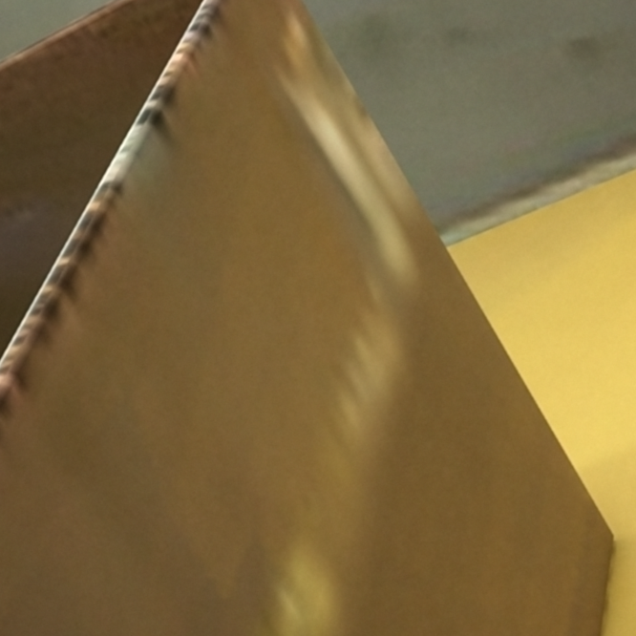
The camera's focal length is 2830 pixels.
[request] closer to camera: the point at x=117, y=17 or the point at x=298, y=546? Answer in a sentence.
[reply] Of the point at x=117, y=17 and the point at x=298, y=546, the lower depth value goes to the point at x=298, y=546.
[request] From this vantage point, how far off is the point at x=14, y=269? Answer in a sentence.
[reply] From the lens, the point at x=14, y=269 is about 1071 millimeters away.
[request] the point at x=72, y=171 vs the point at x=16, y=593, which is further away
Answer in a sentence.
[reply] Comparing the point at x=72, y=171 with the point at x=16, y=593, the object at greater depth is the point at x=72, y=171.
[request] does the point at x=548, y=515 sit closer to the lens than the point at x=591, y=78 does
True or false?
[reply] true
[request] Please determine how far apart the point at x=591, y=78 and the point at x=14, y=269 are. Answer in a sentence.
[reply] distance from the point at x=591, y=78 to the point at x=14, y=269 is roughly 451 millimeters
